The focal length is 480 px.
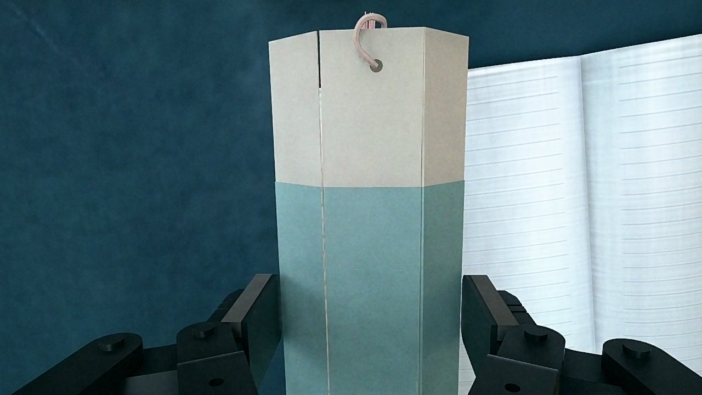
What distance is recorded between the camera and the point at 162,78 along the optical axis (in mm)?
267

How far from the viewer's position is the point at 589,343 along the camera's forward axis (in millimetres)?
276

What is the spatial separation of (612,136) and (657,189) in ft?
0.113

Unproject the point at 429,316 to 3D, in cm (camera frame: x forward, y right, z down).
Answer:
(13.9, 2.3, 3.5)

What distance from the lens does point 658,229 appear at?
0.803 feet

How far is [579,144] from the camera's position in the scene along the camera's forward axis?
0.255 meters

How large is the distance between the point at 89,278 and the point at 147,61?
0.137m

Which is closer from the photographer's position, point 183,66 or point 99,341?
point 99,341

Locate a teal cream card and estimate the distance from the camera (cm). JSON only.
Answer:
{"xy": [383, 291], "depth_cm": 13.5}

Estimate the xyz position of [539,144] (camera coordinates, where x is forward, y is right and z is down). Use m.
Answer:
(0.251, 0.099, -0.028)

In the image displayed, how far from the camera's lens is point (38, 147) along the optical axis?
0.918 feet

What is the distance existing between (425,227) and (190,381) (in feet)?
0.240

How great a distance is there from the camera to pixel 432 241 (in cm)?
13.5

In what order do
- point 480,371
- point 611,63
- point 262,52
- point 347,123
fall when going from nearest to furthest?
point 480,371, point 347,123, point 611,63, point 262,52

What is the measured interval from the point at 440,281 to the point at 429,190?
2.8 centimetres

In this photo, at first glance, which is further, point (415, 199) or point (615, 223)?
point (615, 223)

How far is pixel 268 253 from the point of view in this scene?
0.926 ft

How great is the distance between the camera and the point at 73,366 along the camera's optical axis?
3.77 inches
